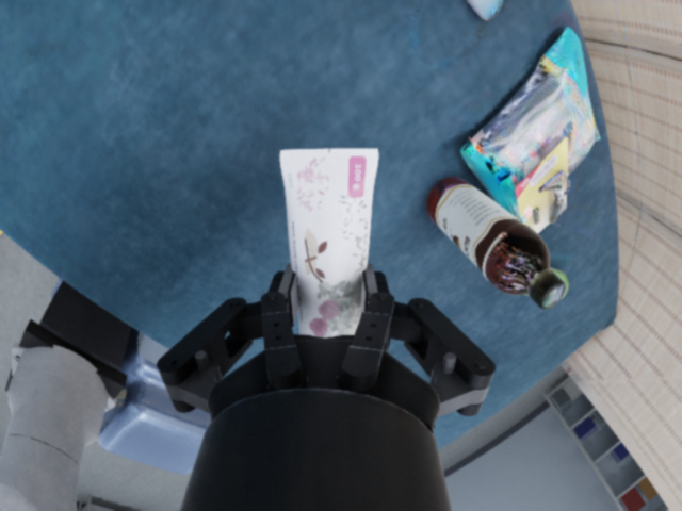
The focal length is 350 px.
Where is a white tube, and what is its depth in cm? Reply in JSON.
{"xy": [346, 193], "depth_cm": 18.1}
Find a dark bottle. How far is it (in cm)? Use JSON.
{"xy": [493, 249], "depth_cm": 28.6}
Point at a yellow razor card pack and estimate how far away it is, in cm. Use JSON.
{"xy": [548, 198], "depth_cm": 40.5}
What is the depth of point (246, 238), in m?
0.37
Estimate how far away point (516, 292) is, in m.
0.28
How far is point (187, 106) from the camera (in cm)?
27.7
